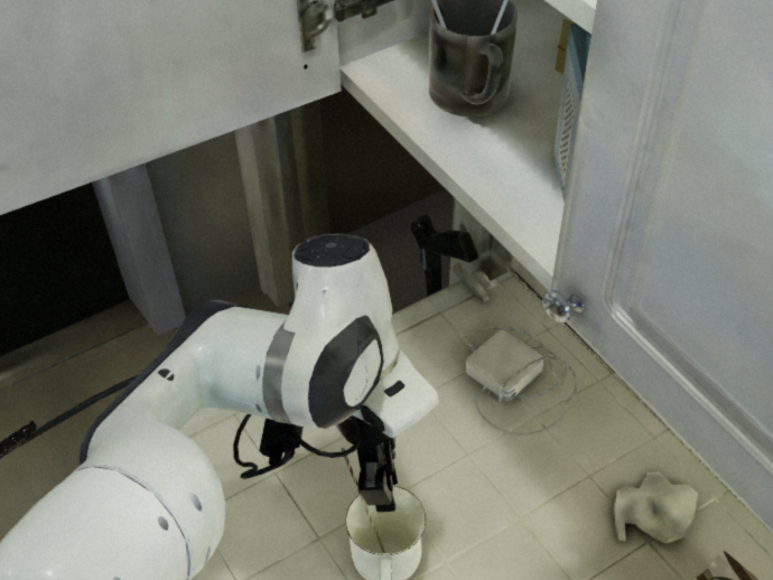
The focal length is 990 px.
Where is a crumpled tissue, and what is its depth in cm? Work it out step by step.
Position in the image: (669, 504)
Edges: (614, 504), (695, 510)
Span in the image = sqrt((695 - 614)^2 + (510 - 504)^2) = 81 px
Real span ≈ 9.6 cm
Depth = focal length * real span / span in the image = 990 * 9.6 / 81 = 117.3 cm
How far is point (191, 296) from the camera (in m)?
2.607
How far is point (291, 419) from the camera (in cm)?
87.1
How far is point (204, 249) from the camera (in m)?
2.519
